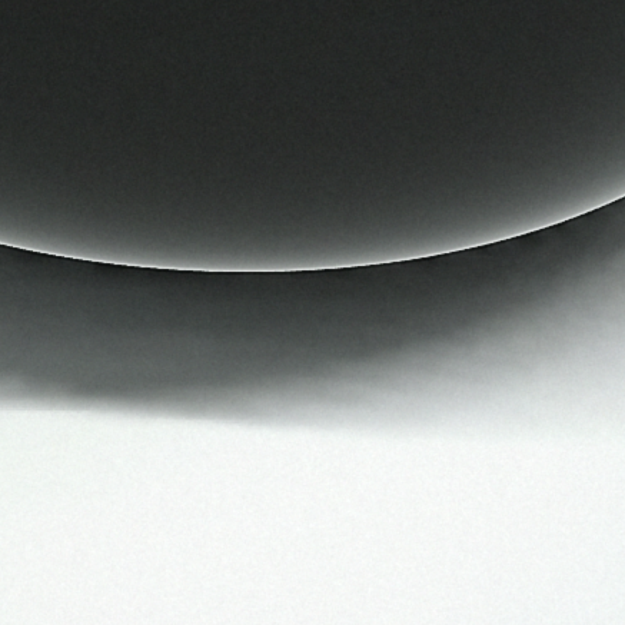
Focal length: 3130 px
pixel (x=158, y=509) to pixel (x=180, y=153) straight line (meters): 0.03
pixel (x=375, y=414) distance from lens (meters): 0.30
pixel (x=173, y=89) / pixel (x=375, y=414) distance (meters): 0.04
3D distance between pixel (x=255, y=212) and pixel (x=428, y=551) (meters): 0.03
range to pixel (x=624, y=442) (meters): 0.30
